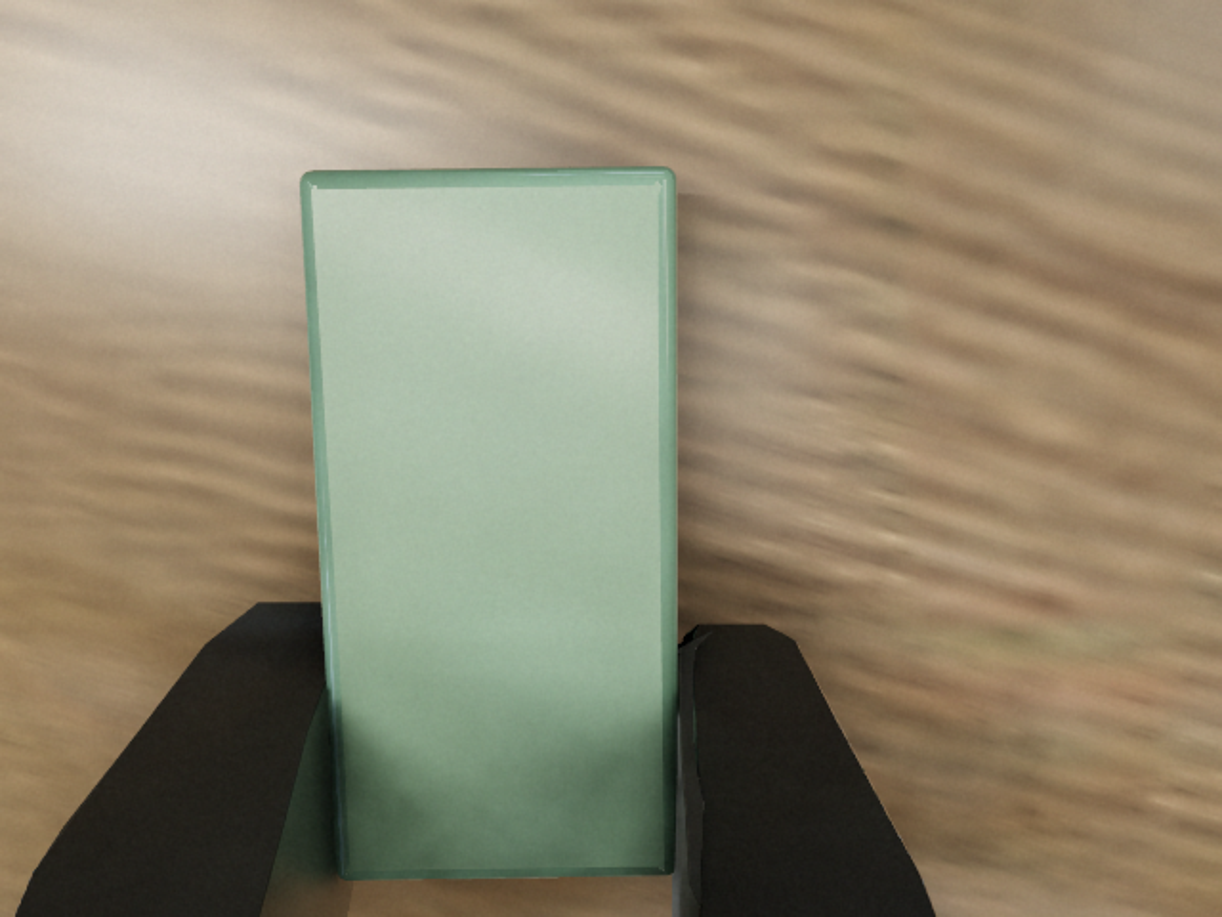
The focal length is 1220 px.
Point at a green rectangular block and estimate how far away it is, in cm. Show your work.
Pixel: (443, 295)
Opposite edges: (488, 168), (497, 878)
Size in pixels = sqrt((497 - 488)^2 + (878 - 168)^2) = 710 px
True size ≈ 6.0 cm
Distance = focal length * true size / size in pixels = 1220 * 6.0 / 710 = 10.3 cm
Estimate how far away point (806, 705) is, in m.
0.101
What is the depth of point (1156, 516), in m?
0.136
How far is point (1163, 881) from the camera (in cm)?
14.4
